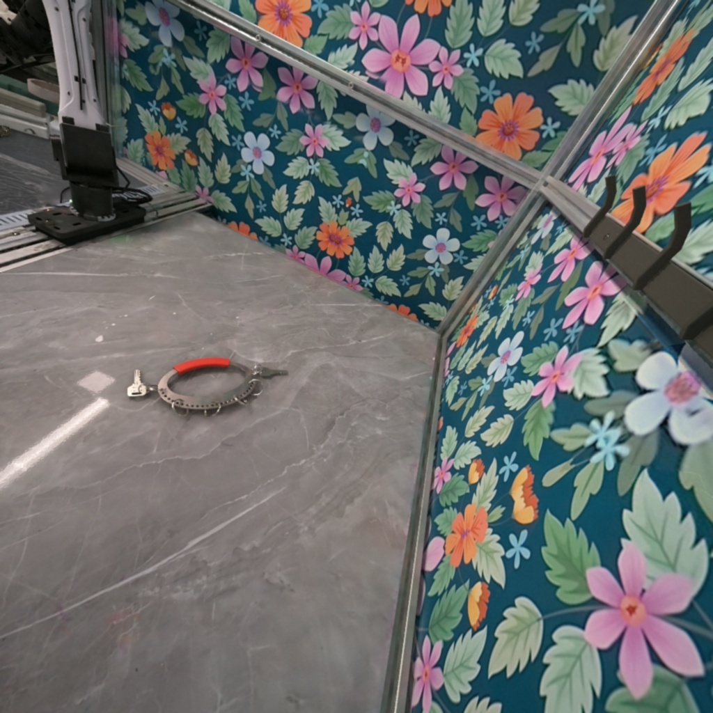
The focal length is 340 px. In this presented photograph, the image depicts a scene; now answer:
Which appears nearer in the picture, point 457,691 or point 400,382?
point 457,691

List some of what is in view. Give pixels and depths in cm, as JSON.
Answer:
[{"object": "gray keyring", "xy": [214, 361], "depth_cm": 52.3}]

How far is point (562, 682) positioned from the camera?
0.727 ft

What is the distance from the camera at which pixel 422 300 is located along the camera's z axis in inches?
36.43

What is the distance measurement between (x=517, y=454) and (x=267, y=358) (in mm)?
408

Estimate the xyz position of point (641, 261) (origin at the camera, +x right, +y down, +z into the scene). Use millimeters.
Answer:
(232, -77, 278)

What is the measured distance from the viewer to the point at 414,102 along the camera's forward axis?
0.70 meters

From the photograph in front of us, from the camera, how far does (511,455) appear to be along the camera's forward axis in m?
0.40

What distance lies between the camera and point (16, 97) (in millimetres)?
777

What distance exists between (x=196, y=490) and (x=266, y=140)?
2.605ft

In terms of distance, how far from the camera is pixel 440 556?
430 mm

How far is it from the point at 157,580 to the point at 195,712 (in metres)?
0.11

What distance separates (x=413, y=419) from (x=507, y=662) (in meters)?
0.37

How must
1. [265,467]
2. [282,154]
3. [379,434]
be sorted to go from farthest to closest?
1. [282,154]
2. [379,434]
3. [265,467]

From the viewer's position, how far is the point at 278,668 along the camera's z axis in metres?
0.31

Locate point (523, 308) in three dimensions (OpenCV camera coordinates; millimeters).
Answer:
(275, -79, 563)

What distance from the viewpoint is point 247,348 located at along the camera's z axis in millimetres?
590

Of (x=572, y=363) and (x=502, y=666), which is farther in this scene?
(x=572, y=363)
